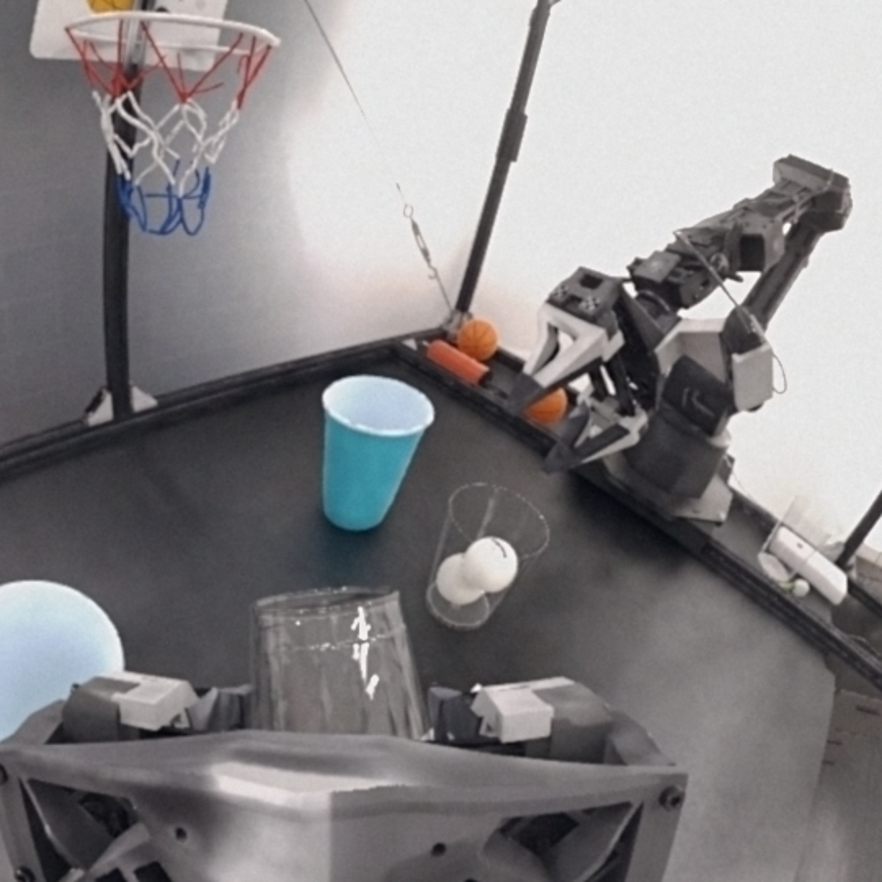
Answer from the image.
the glass @ x=456, y=580 z-depth ... 35 cm
the blue cup @ x=363, y=458 width, estimated ... 7 cm
the blue cup @ x=363, y=458 length estimate ... 13 cm
the toy basketball hoop @ x=185, y=8 depth from viewpoint ... 29 cm
